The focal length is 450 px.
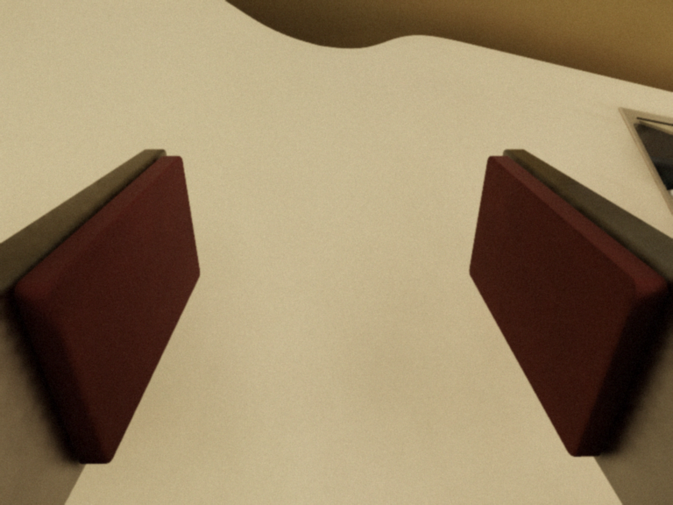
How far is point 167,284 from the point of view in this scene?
0.223ft

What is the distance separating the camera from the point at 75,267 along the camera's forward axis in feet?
0.141

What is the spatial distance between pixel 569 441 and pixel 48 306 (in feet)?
0.182

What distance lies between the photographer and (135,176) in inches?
2.51

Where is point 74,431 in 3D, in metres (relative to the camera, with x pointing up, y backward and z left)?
(-0.019, -0.047, 0.027)

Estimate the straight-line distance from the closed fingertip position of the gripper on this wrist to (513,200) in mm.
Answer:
30

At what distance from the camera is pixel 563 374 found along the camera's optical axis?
52 millimetres

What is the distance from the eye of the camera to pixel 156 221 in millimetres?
63

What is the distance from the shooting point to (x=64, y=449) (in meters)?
0.046

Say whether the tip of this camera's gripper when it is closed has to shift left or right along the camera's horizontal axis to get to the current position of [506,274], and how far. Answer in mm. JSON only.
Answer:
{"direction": "right", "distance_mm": 26}

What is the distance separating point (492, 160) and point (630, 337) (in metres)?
0.039

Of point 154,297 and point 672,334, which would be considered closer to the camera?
point 672,334

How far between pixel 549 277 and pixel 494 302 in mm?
19

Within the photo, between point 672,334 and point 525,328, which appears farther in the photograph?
point 525,328

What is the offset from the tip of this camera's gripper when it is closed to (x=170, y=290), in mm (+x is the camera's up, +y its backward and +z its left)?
(-12, 12, 25)

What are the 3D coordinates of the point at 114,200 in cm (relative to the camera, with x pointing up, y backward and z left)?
(0.7, -5.7, 2.8)

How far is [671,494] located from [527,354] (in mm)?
23

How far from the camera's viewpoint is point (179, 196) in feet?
0.241

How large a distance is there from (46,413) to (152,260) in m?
0.024

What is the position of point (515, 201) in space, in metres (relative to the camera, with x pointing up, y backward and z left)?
(0.007, -0.065, -0.026)

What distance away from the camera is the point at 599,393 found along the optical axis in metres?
0.046

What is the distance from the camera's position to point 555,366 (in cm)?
5.4

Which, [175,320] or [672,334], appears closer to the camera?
[672,334]
